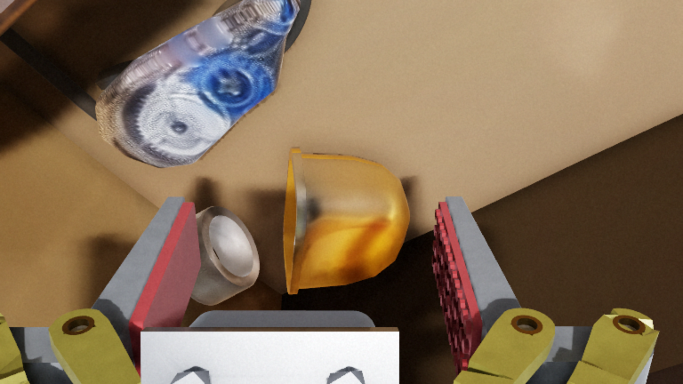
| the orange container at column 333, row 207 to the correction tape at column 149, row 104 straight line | 76mm. |
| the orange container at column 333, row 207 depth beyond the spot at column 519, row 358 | 136mm. |
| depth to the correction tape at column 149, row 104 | 234mm. |
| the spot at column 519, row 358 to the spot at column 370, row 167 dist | 158mm. |
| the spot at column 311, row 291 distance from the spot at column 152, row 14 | 164mm. |
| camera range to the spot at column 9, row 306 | 223mm. |
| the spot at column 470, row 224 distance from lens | 177mm. |
